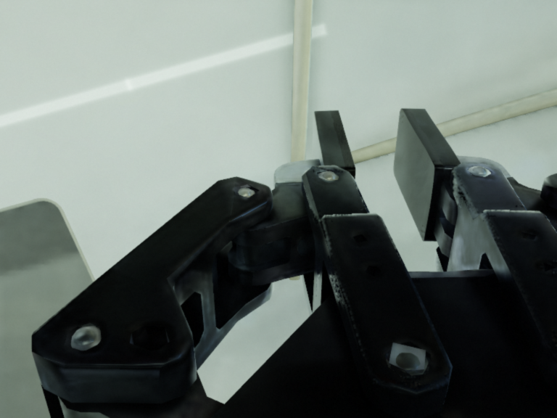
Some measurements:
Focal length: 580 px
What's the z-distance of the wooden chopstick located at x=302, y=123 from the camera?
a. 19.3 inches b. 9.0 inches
b.
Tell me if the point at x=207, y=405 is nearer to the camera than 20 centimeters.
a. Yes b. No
a.
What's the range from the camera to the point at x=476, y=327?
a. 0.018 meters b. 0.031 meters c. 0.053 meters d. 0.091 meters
d.
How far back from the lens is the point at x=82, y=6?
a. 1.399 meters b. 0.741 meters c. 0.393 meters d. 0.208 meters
d.
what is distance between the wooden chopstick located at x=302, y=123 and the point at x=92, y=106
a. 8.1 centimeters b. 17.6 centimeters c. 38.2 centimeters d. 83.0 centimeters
a.
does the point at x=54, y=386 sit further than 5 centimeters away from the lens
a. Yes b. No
a.
